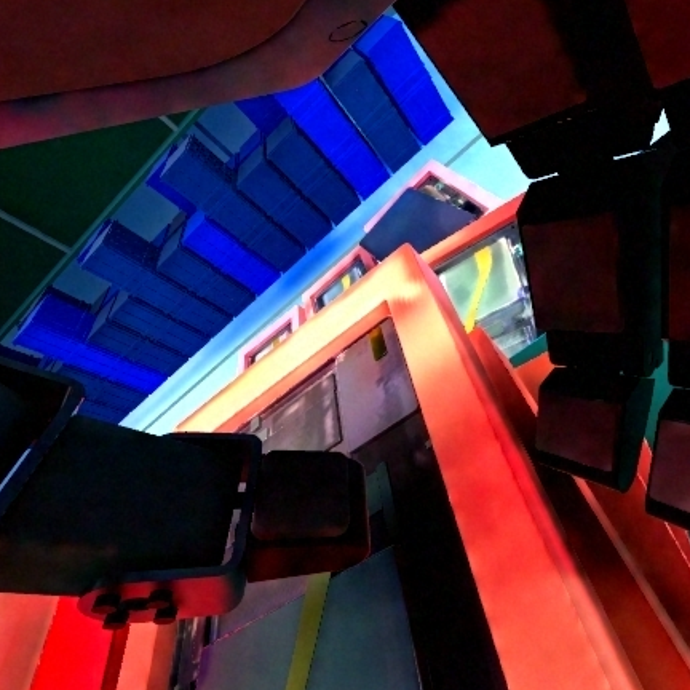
> Could you estimate how far pixel (612,556) is from the camera?
10.0 cm
> Depth to pixel (13,497), please.
7.9 cm
> What's the distance to pixel (497,77) from the camera position?
6.9 cm
> How far is pixel (416,513) from where the picture was taken?
14.0 cm
> depth from camera for pixel (539,679)
7.7 cm
> quick q: pixel (435,166) farther from cam than pixel (628,622)? Answer yes or no.
yes
